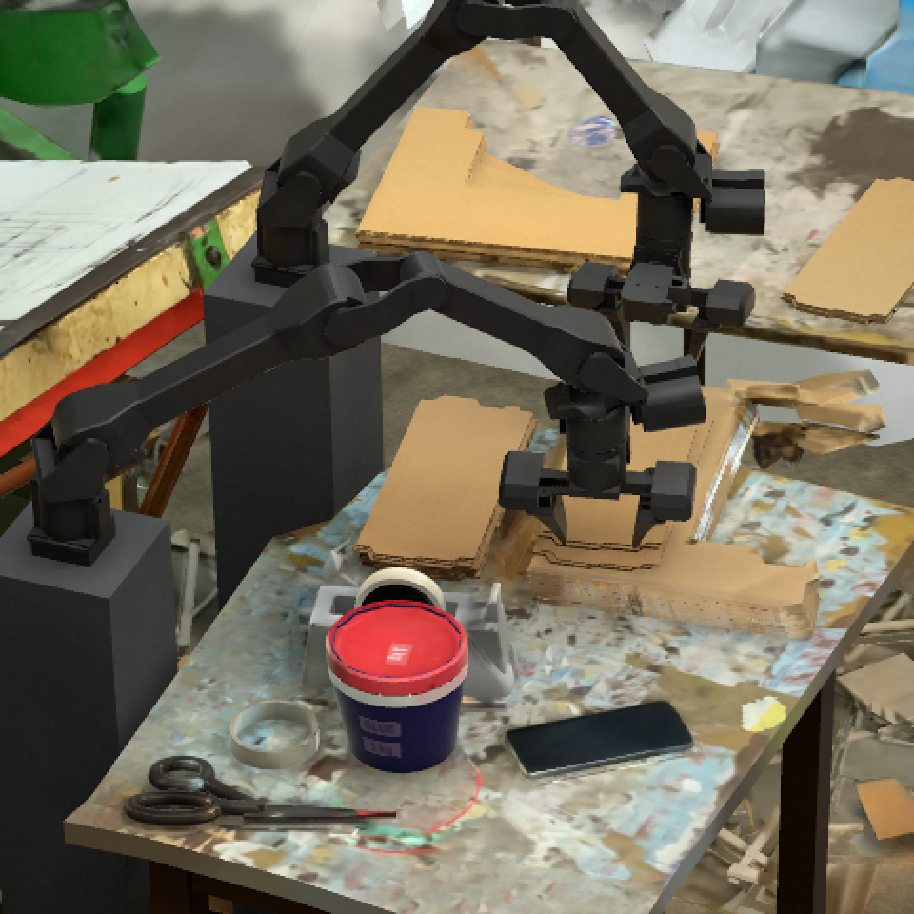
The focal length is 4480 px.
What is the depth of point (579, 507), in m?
4.465
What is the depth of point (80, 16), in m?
5.254
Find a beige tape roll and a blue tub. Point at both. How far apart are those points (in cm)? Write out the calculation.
Beige tape roll: at (309, 743), depth ≈ 419.1 cm
Blue tub: at (417, 732), depth ≈ 414.1 cm
Difference in the image plane ≈ 10.1 cm
Depth difference = 419.1 - 414.1 = 5.0 cm
Total distance = √(difference in the image plane² + depth difference²) = √(10.1² + 5.0²) = 11.3 cm
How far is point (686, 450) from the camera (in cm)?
454.8
